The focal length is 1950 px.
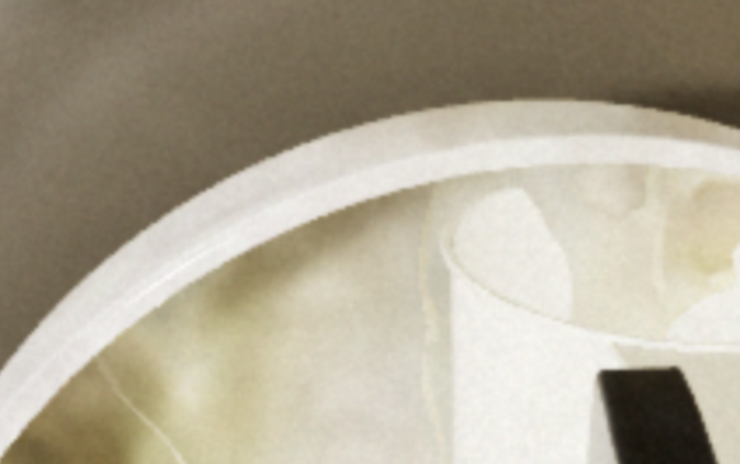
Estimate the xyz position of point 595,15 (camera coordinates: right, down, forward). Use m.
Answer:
(0.032, -0.031, 0.276)

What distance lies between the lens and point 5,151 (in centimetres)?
27.1

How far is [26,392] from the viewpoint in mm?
208

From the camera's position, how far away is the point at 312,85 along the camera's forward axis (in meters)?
0.274

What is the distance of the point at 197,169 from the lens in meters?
0.275

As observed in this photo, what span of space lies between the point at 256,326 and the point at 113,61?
0.056 m

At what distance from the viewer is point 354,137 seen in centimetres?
22.2

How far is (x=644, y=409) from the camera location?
15.6 cm

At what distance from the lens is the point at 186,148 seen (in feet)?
0.900

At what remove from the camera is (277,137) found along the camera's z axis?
27.5 cm

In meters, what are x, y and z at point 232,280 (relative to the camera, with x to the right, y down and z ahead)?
(-0.016, 0.006, 0.226)

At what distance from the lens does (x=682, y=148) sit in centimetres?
20.8

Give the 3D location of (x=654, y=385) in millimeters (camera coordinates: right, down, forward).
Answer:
(23, 13, 160)
